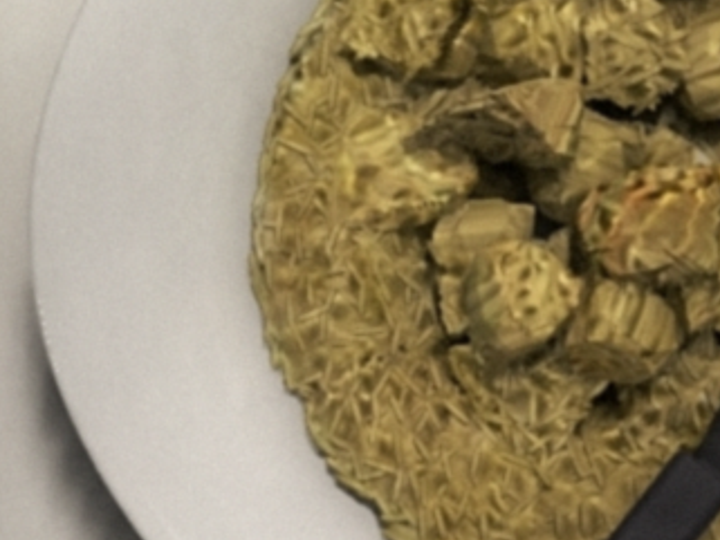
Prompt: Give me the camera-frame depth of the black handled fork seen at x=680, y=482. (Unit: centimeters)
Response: 32.0

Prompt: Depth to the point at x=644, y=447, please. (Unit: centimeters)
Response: 34.0

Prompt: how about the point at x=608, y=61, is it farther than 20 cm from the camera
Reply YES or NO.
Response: YES

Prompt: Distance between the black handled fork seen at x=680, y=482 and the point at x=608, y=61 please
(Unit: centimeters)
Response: 7.6

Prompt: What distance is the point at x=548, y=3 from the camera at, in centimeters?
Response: 34.1

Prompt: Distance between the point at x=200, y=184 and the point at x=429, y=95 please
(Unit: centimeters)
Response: 4.5

